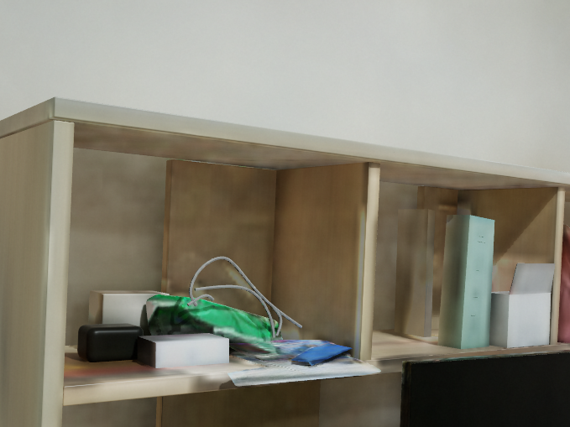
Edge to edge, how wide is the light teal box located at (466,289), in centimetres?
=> 7.7 centimetres
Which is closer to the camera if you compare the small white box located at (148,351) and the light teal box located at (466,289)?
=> the small white box
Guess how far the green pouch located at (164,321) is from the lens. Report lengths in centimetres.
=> 86.8 centimetres
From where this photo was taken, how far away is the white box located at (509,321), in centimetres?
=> 107.1 centimetres
